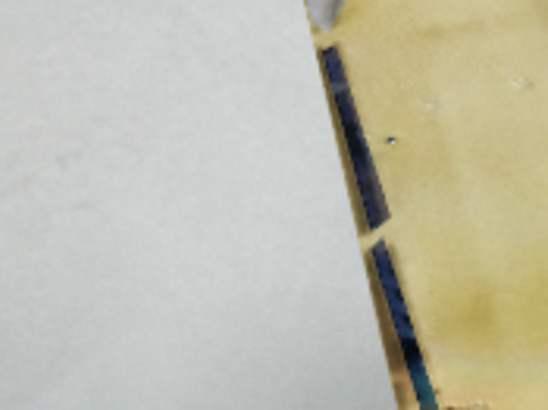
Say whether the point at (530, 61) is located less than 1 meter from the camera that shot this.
no
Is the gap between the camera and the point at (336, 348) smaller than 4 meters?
yes
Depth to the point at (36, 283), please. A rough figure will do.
I'd say 3.0 meters.
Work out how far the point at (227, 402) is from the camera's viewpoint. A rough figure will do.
Around 2.9 meters.
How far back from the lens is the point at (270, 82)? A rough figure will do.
It's roughly 3.1 meters from the lens.
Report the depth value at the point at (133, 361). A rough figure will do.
That's 2.9 meters.
